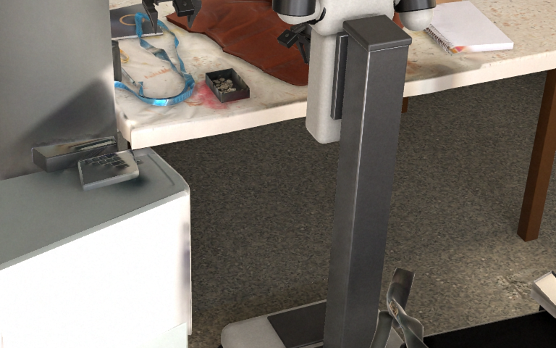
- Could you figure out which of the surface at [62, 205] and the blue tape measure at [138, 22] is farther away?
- the blue tape measure at [138, 22]
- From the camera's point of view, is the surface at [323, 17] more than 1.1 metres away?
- yes
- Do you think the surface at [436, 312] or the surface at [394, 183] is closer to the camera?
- the surface at [436, 312]
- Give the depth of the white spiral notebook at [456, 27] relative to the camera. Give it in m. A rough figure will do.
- 3.4 metres
